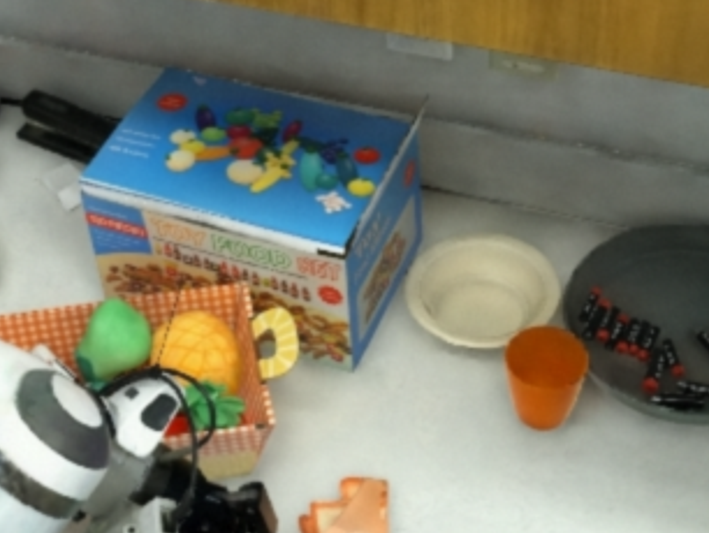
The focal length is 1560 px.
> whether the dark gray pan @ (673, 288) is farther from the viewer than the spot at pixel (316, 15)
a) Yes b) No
a
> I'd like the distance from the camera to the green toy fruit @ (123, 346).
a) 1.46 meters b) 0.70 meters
a
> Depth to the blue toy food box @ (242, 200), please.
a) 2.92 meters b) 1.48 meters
b
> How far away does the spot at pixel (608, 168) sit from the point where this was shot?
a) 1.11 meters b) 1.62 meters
b
